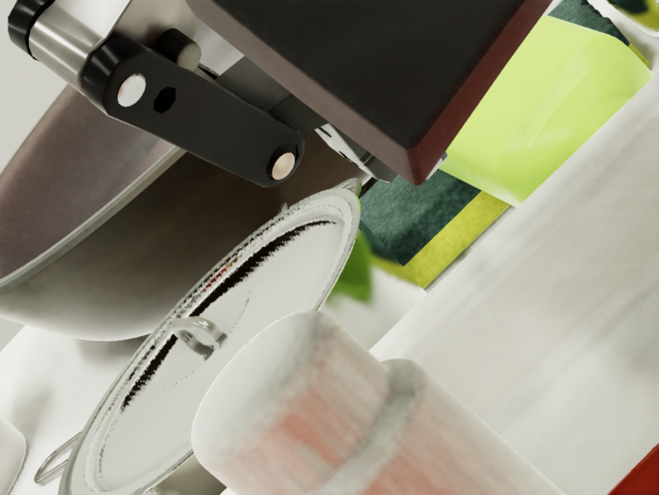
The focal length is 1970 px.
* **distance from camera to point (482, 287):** 392 mm
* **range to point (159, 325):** 516 mm
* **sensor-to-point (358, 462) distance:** 293 mm
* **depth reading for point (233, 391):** 302 mm
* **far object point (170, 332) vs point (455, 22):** point (170, 332)
